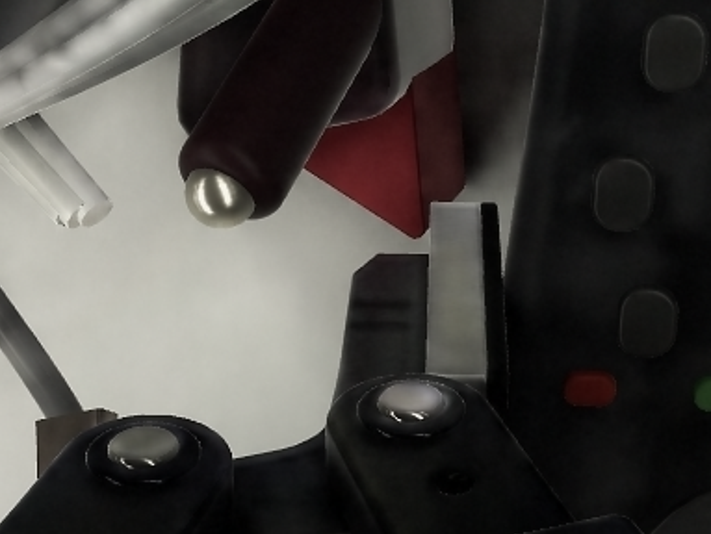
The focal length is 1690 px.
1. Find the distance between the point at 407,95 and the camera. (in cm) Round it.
17cm
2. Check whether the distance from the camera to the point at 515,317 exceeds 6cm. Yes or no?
yes
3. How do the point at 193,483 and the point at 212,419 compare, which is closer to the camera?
the point at 193,483
